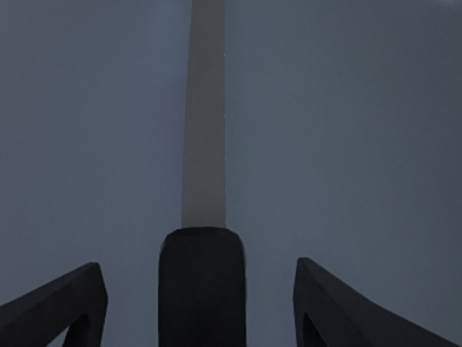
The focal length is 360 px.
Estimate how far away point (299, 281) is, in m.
0.086
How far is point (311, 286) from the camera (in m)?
0.072
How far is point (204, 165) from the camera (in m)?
0.107
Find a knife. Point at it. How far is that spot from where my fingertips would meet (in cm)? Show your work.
Where the fingertips would meet: pixel (195, 280), depth ≈ 9.4 cm
Knife: pixel (202, 296), depth ≈ 9.0 cm
Forward = object depth − fingertip depth = 9.0 − 9.4 = -0.4 cm
Right of the fingertips ≈ 0.2 cm
Down from the fingertips ≈ 0.4 cm
Total distance = √(forward² + right² + down²) = √((-0.4)² + 0.2² + 0.4²) = 0.6 cm
